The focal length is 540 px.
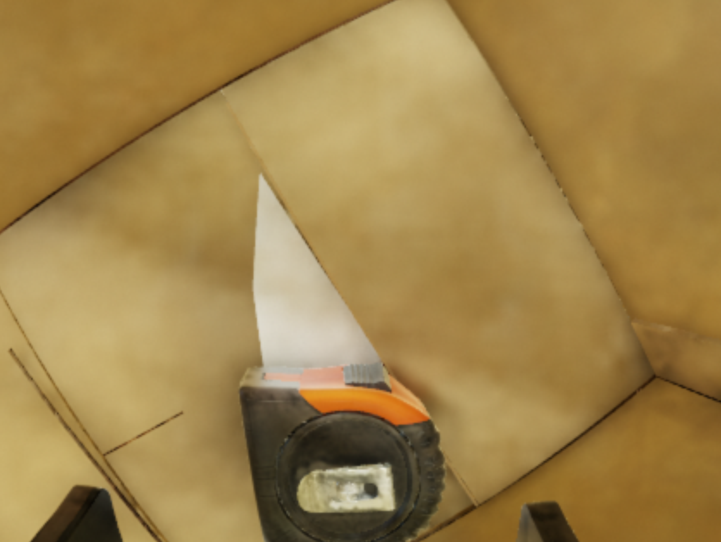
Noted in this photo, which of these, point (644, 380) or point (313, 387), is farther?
point (644, 380)

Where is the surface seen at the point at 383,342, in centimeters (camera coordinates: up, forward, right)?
(-2.7, 20.6, 0.9)

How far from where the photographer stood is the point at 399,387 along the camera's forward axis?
0.196 m

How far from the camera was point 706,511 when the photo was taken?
13.4 centimetres

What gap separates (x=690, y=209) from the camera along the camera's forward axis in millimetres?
139

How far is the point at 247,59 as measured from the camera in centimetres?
18.3

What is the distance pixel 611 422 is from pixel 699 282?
3.34 inches

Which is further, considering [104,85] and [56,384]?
[56,384]

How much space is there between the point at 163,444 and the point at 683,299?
208mm

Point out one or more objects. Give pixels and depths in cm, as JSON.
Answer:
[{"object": "black measuring tape", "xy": [344, 485], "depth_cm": 17.5}]

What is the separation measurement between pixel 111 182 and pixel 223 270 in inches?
2.25

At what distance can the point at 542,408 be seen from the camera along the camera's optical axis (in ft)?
0.702

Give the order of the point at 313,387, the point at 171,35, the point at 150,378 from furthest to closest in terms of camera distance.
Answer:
the point at 150,378 → the point at 313,387 → the point at 171,35

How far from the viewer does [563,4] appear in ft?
0.445

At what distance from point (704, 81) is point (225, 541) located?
23.9 centimetres

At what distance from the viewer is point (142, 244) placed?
19.8cm

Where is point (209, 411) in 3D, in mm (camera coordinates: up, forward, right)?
(-57, 207, -60)

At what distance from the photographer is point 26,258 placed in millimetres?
194
